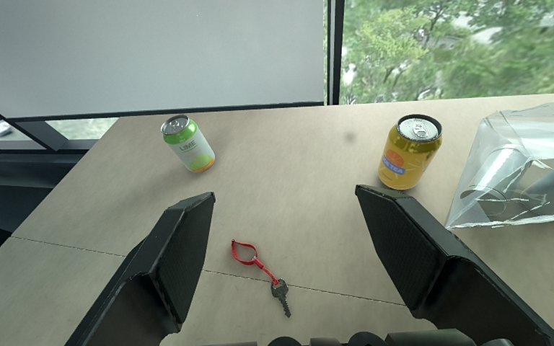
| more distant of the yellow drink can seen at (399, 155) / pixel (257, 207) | Pixel (257, 207) |
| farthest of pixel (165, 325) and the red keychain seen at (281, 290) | The red keychain seen at (281, 290) |
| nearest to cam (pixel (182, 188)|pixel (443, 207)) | Pixel (443, 207) |
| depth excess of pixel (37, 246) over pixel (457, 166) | 5.9 centimetres |
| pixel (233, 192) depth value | 42.1 centimetres |
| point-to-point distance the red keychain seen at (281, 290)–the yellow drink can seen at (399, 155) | 25.1 centimetres |
